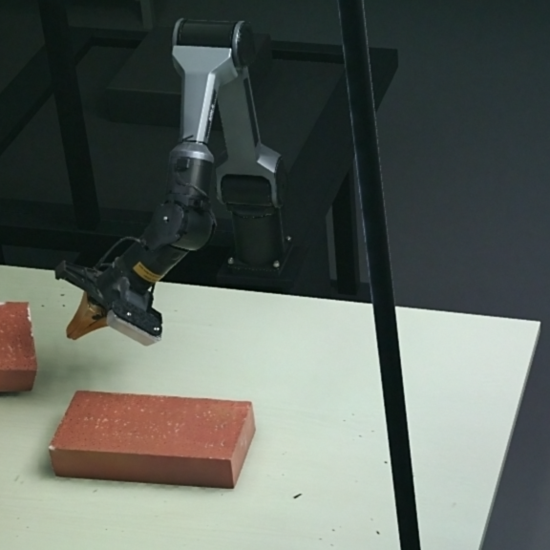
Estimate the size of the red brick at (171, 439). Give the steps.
Physical span ≈ 24.9 cm
Edges: (55, 432), (250, 445)
Apparent span = √((250 - 55)² + (445 - 432)²) = 195 px
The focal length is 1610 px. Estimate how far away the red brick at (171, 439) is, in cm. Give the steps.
Distance = focal length · physical span / apparent span = 1610 · 24.9 / 195 = 205.6 cm
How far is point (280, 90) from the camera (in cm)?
296.4
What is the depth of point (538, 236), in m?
3.88
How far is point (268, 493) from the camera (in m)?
2.03
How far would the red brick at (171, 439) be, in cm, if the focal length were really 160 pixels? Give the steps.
Distance = focal length · physical span / apparent span = 160 · 24.9 / 195 = 20.4 cm
